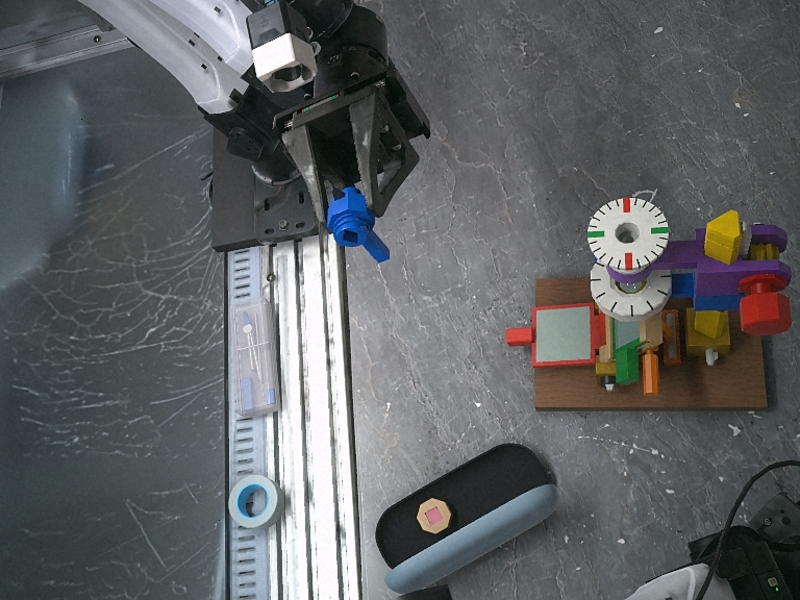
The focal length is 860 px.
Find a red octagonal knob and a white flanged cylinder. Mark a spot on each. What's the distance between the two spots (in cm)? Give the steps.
Red octagonal knob: pixel (763, 313), depth ≈ 61.0 cm
White flanged cylinder: pixel (620, 242), depth ≈ 61.3 cm
Gap across the image ≈ 11.2 cm
Depth gap = 61.3 - 61.0 = 0.3 cm
Straight-line distance = √(gap across the image² + depth gap²) = √(11.2² + 0.3²) = 11.2 cm
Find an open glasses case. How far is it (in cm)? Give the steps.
Pixel: (501, 484)
Edge pixels: (384, 560), (543, 469)
Size in pixels = √((543 - 384)² + (560 - 469)²) = 183 px
True size ≈ 16.9 cm
Distance from the camera = focal length · true size / size in pixels = 860 · 16.9 / 183 = 79.4 cm
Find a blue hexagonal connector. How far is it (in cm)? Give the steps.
Pixel: (349, 229)
Edge pixels: (333, 236), (374, 215)
Size in pixels = √((374 - 333)² + (236 - 215)²) = 46 px
True size ≈ 3.1 cm
Distance from the camera = focal length · true size / size in pixels = 860 · 3.1 / 46 = 58.0 cm
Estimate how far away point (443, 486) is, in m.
0.810
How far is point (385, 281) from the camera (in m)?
0.919
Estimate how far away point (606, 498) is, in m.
0.779
